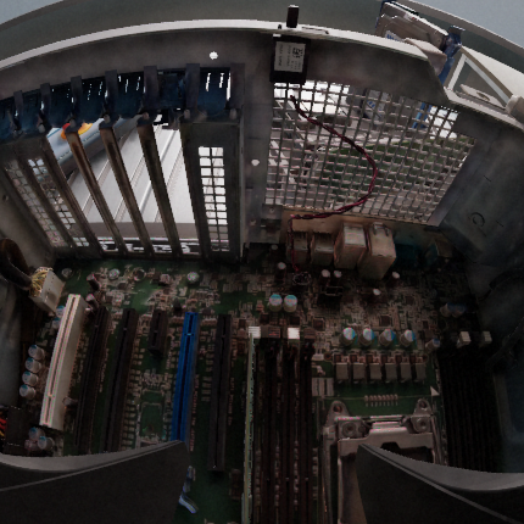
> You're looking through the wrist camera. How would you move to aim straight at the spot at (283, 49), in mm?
Just 4 mm to the right and 141 mm up.
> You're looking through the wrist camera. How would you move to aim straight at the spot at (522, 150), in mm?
Just 130 mm to the right and 112 mm up.
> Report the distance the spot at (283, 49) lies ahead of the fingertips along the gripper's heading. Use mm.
57 mm or so.
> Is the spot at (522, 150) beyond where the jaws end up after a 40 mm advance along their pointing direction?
yes
